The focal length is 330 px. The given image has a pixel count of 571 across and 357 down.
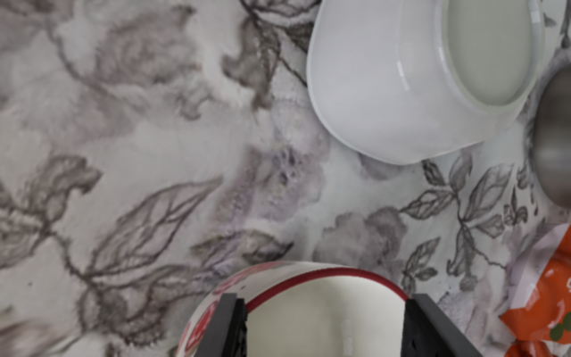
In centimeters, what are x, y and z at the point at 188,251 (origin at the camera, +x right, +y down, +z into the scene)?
(-4.5, 3.4, 15.5)

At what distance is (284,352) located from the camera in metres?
0.173

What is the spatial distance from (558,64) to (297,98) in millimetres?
242

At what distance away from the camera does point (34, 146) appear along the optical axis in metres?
0.127

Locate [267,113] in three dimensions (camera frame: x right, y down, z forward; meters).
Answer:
(-0.009, -0.032, 0.167)

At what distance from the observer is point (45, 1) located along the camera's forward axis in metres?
0.126

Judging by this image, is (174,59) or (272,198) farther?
(272,198)

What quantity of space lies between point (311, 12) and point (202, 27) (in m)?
0.058

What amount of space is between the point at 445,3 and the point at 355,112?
0.180ft

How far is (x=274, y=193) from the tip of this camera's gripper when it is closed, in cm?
9.1

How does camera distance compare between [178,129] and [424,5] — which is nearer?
[424,5]

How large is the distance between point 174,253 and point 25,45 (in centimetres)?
10.0

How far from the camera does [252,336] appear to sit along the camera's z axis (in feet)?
0.539

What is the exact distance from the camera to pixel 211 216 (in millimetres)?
159

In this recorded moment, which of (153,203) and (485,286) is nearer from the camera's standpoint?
(153,203)

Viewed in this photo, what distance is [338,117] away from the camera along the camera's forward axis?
16.7 centimetres

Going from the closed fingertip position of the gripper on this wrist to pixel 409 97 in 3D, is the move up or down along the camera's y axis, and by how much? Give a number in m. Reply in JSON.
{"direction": "up", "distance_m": 0.075}

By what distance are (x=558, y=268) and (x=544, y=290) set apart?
0.020m

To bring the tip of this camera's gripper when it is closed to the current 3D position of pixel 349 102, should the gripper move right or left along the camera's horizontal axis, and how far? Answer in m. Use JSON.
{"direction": "right", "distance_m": 0.020}

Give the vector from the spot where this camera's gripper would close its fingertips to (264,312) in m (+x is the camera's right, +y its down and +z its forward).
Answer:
(-0.021, 0.025, 0.077)

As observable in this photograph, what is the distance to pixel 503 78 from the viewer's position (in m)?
0.148

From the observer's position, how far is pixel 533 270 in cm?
25.4

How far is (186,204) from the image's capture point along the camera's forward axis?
15.3cm

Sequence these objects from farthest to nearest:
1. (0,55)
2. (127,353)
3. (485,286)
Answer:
(485,286), (127,353), (0,55)

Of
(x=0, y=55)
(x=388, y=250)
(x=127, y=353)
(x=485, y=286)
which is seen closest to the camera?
(x=0, y=55)

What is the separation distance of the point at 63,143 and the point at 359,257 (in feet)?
0.525

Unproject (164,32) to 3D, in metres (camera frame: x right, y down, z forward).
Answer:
(-0.052, -0.063, 0.144)
